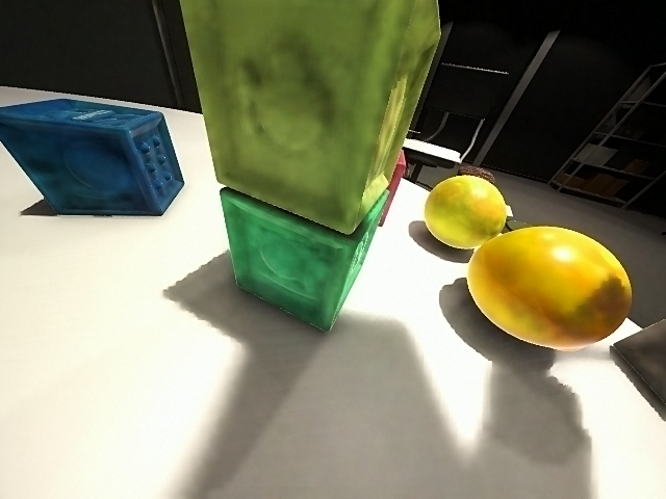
the chair at <474, 88> → the yellow lemon at <467, 224> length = 1887 mm.
the blue cube at <74, 155> → the yellow fruit at <541, 307> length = 237 mm.
the white slab at <455, 160> → the surface at <313, 241> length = 1550 mm.
the surface at <481, 358> → the surface at <82, 238> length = 220 mm.
the surface at <657, 398> → the surface at <546, 272> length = 93 mm.
the surface at <124, 209> → the surface at <179, 383> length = 125 mm.
the yellow lemon at <467, 224> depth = 139 mm.
